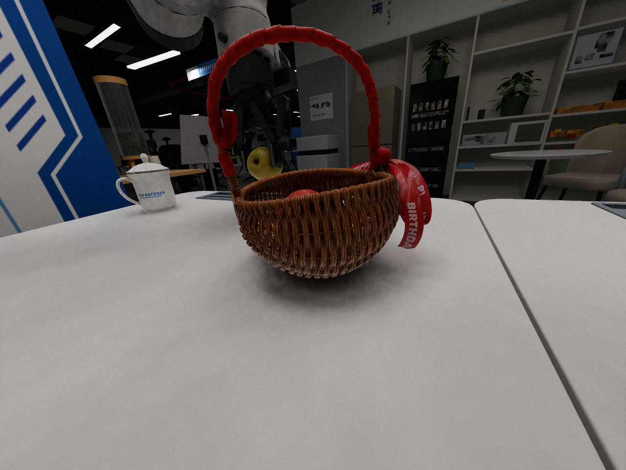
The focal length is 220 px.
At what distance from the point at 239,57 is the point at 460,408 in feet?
0.914

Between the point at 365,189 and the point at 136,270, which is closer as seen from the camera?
the point at 365,189

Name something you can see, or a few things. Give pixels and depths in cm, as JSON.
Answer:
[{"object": "white lid", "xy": [135, 170], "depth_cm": 51.7}, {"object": "brown wicker basket", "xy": [379, 203], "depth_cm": 17.7}, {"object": "white mug", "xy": [157, 186], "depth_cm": 54.1}]

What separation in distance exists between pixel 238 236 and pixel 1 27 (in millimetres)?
918

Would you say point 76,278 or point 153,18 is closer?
point 76,278

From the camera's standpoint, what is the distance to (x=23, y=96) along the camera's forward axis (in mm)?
627

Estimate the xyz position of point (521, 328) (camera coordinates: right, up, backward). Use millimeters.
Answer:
(143, -64, -152)

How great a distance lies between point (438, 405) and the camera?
0.112m

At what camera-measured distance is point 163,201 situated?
0.557 m

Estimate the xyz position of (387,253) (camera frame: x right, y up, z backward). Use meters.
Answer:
(0.089, -0.022, -0.267)

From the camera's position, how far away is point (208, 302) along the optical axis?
0.666 ft

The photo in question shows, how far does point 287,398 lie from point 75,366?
14.9 centimetres

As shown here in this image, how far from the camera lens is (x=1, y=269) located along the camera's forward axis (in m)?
0.305

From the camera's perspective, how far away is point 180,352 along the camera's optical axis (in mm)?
153

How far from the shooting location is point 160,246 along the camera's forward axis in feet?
1.114

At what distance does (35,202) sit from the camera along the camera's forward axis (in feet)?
2.201

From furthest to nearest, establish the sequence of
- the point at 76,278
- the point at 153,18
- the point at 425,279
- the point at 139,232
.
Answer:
the point at 139,232
the point at 153,18
the point at 76,278
the point at 425,279

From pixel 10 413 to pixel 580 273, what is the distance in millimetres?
426
